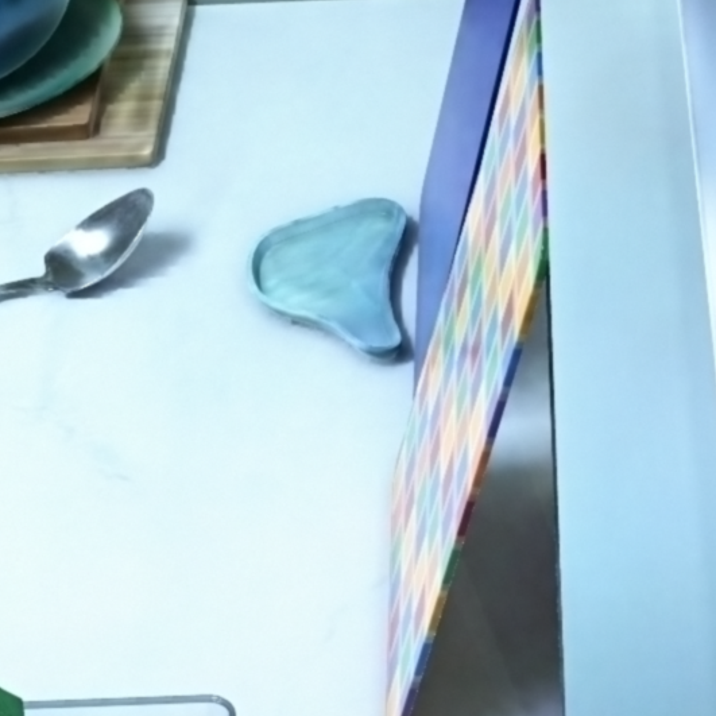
1. Determine whether the colorful checkered cutting board at pixel 440,413 is positioned at a distance of less than 1.1 meters from the camera.
[A] No [B] Yes
A
2. Determine whether point 495,677 is positioned at a distance of less than 3 meters from the camera.
[A] Yes [B] No
A
3. Determine whether point 429,341 is positioned at a distance of less than 1 meter from the camera.
[A] Yes [B] No
B
4. Determine whether point 97,175 is positioned at a distance of less than 5 meters from the camera.
[A] No [B] Yes
B
5. Determine whether the silver spoon at pixel 85,259 is positioned at a distance of less than 0.9 meters from the camera.
[A] Yes [B] No
B
6. Determine whether point 89,492 is positioned at a distance of less than 3 meters from the camera.
[A] Yes [B] No
A
7. What's the depth of the wooden board at pixel 142,47 in this frame?
[A] 2.08 meters [B] 7.72 meters [C] 3.22 meters [D] 4.99 meters
A
